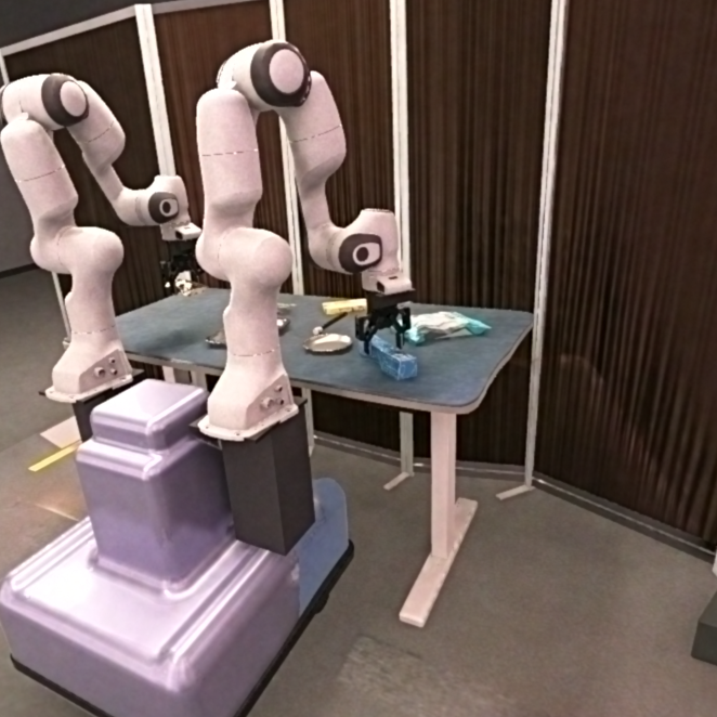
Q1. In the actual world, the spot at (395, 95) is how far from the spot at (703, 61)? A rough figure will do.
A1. 0.8 m

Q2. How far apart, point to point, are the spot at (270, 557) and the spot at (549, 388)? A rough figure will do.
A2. 1.2 m

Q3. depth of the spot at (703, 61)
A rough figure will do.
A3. 1.5 m

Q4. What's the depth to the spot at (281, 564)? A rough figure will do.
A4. 1.3 m

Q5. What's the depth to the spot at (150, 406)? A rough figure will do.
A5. 1.2 m

